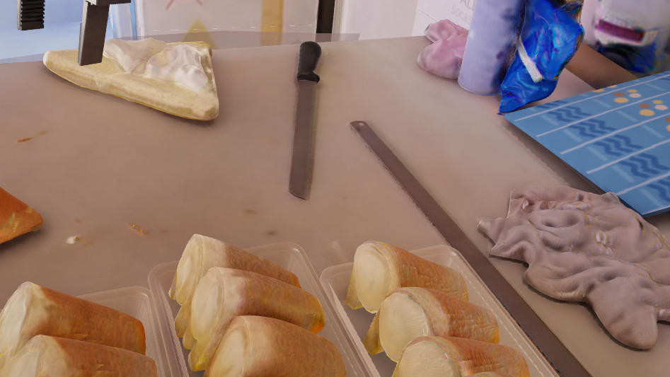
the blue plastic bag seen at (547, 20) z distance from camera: 835 millimeters
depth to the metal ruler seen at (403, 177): 725 millimeters
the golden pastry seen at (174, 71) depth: 809 millimeters
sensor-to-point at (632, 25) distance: 1059 millimeters
